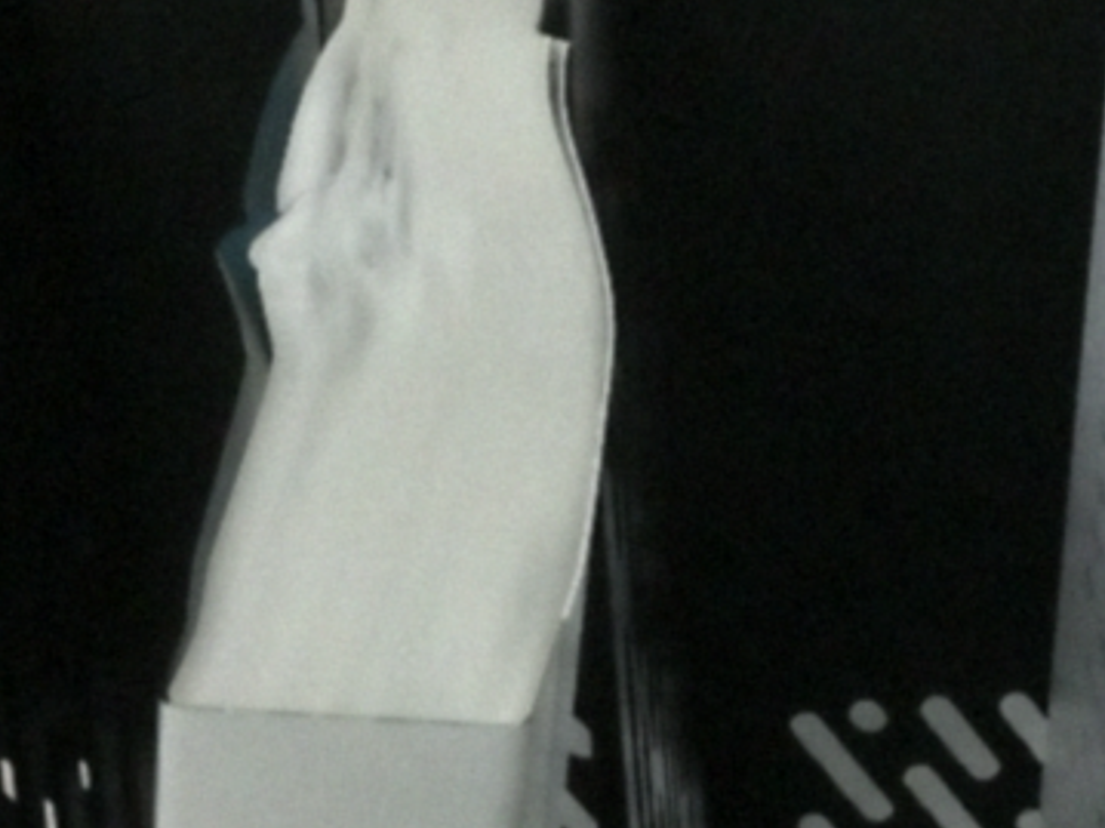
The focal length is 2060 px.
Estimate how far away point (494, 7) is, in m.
0.204
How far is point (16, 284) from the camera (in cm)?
26.5
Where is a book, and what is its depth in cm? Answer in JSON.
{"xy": [401, 420], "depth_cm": 10.7}
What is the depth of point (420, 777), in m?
0.082
